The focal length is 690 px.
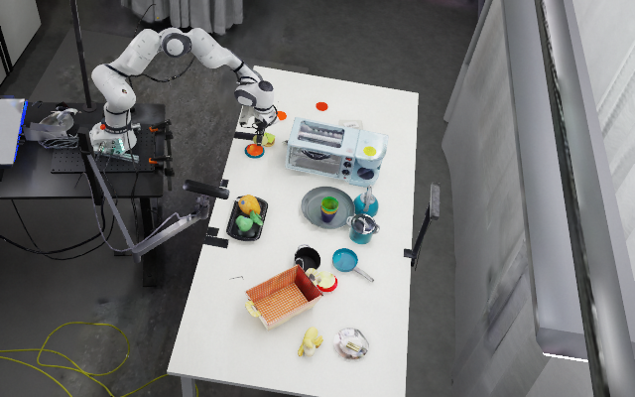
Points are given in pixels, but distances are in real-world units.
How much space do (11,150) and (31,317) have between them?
975 mm

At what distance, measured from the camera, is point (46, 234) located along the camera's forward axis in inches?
151.81

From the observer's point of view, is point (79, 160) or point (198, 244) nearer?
point (79, 160)

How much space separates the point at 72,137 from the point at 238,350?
4.405ft

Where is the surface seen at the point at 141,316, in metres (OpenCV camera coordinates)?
(-0.920, 0.614, 3.604)

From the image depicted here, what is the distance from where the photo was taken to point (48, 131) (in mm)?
3148

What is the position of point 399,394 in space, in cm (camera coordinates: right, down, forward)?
(31.6, 75.7, 266.4)

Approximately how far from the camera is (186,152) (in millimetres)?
4363

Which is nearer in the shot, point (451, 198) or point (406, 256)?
point (406, 256)

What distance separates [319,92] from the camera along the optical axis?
371.1 centimetres

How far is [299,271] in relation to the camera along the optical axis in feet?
9.439

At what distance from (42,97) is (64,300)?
1.577m

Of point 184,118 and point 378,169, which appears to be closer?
point 378,169

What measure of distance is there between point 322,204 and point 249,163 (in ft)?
1.513

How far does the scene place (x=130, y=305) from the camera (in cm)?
363.7

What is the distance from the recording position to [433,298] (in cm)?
387.8

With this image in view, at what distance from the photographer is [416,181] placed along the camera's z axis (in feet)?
14.532
